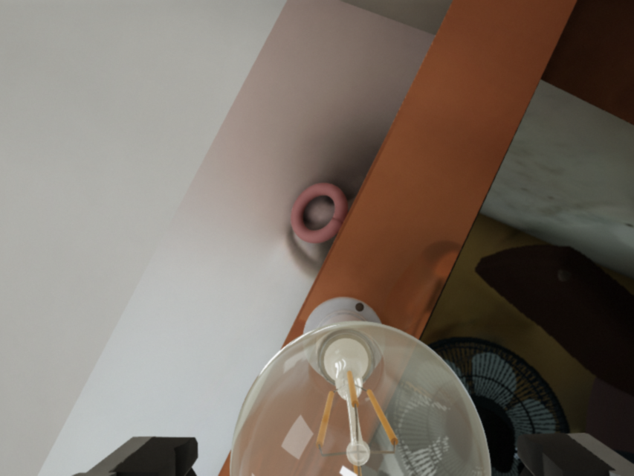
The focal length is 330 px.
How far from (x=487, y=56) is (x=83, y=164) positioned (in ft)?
1.292

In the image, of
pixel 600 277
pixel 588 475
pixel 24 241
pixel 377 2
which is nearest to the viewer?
pixel 588 475

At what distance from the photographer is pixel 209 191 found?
0.347m

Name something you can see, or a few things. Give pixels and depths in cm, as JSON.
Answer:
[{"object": "pink ring", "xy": [320, 233], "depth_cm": 29.8}]

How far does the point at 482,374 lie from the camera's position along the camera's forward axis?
0.212 meters

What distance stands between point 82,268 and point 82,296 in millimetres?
29

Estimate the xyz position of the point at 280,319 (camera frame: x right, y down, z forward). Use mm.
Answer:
(-35, 79, 328)

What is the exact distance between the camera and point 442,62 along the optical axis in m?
0.226

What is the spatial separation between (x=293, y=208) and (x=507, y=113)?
7.53 inches

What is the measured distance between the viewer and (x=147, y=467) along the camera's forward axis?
0.225ft

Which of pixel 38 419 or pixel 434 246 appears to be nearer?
pixel 434 246

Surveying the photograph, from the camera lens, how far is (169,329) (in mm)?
340

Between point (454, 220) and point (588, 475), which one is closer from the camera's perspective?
point (588, 475)

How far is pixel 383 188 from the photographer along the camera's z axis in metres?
0.222

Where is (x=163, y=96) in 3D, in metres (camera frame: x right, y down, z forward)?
(-0.162, -0.150, 0.362)

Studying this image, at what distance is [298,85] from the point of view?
34.5 cm

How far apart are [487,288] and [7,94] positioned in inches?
20.46

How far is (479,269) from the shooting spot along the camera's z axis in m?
0.217
